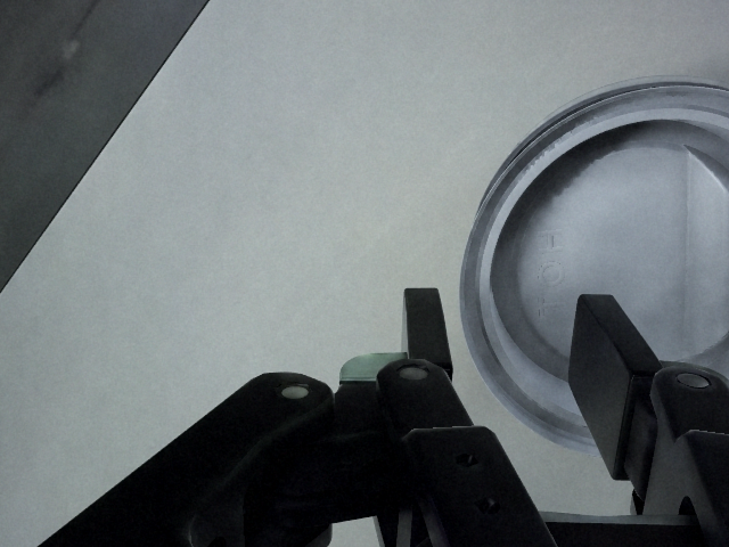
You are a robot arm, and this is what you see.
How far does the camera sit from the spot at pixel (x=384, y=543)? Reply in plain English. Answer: It's roughly 0.122 metres from the lens.
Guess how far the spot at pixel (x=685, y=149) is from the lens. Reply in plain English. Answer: 0.189 metres from the camera.
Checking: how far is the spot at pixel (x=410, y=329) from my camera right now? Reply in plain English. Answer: 0.150 metres.
